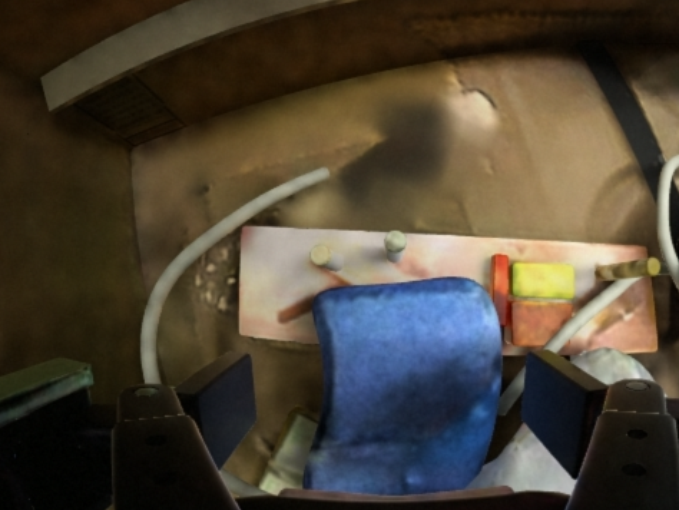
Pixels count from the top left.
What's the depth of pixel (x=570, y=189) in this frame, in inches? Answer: About 6.8 inches
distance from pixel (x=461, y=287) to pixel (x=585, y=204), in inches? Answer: About 3.8 inches
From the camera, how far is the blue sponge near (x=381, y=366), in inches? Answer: About 5.2 inches
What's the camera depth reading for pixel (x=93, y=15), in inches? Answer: About 4.1 inches
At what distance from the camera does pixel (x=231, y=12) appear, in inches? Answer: About 4.6 inches
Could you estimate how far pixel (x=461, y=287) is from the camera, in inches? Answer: About 5.3 inches
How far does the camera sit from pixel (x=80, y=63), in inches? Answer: About 4.8 inches
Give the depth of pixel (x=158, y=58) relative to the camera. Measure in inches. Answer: About 4.8 inches
